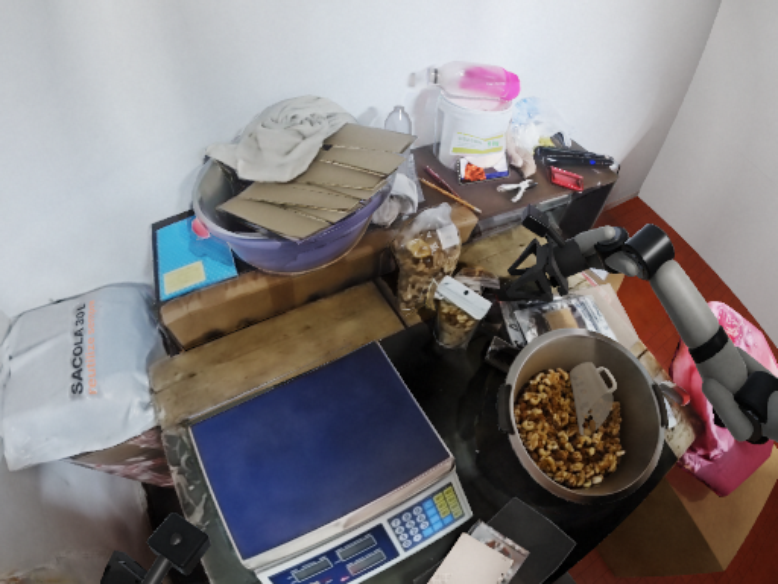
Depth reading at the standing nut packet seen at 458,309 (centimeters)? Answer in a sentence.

Its depth is about 67.7 cm.

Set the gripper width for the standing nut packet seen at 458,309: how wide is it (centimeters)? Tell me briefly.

About 9.5 cm across.

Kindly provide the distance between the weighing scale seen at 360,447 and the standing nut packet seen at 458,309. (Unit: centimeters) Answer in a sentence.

My estimate is 30.0 cm.

